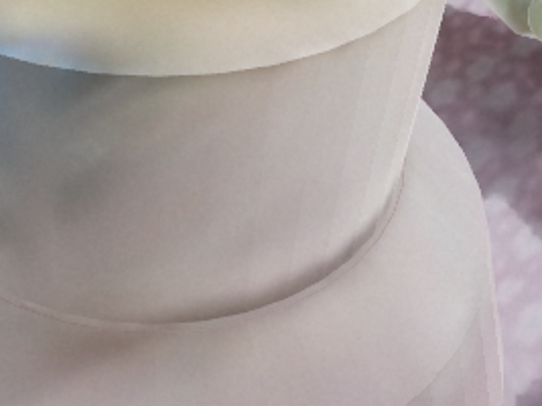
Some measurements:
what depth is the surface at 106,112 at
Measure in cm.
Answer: 3.6 cm
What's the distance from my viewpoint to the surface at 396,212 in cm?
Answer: 5.3 cm
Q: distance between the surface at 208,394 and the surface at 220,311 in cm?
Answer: 0.4 cm
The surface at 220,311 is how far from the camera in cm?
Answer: 4.6 cm
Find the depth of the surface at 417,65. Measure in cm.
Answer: 4.3 cm
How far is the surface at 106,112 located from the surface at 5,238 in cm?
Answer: 1.0 cm
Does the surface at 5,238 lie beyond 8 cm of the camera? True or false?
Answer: false
